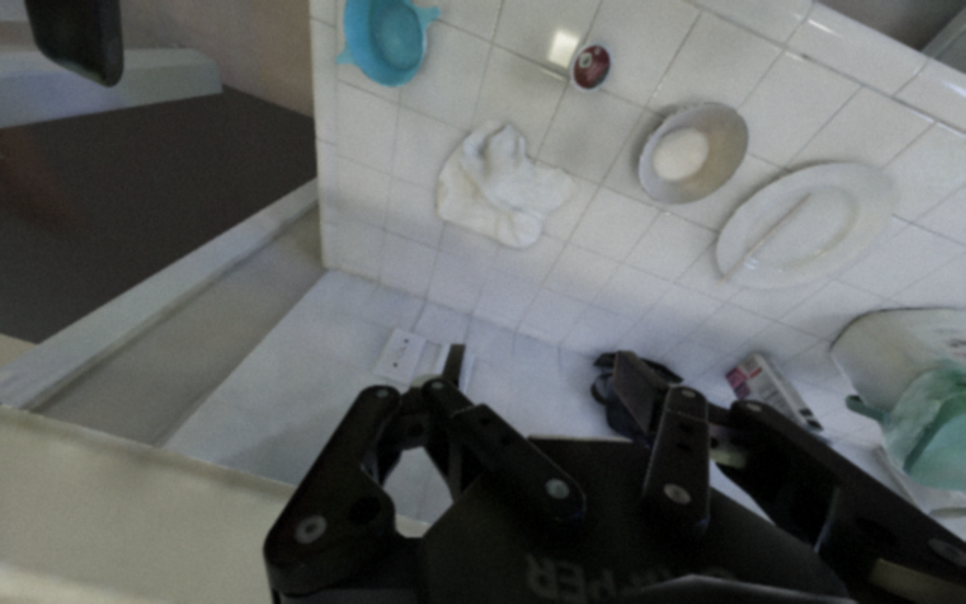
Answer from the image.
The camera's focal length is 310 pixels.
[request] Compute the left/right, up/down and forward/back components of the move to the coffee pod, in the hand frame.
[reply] 10.6 cm right, 24.4 cm up, 27.9 cm forward
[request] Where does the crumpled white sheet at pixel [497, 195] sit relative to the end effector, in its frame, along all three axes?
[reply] 0.8 cm left, 10.3 cm up, 38.5 cm forward
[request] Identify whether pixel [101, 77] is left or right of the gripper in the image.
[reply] left
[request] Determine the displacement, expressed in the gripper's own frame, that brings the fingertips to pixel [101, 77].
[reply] 29.3 cm left, 16.5 cm up, 9.5 cm forward
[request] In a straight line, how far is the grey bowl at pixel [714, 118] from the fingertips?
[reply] 44.3 cm
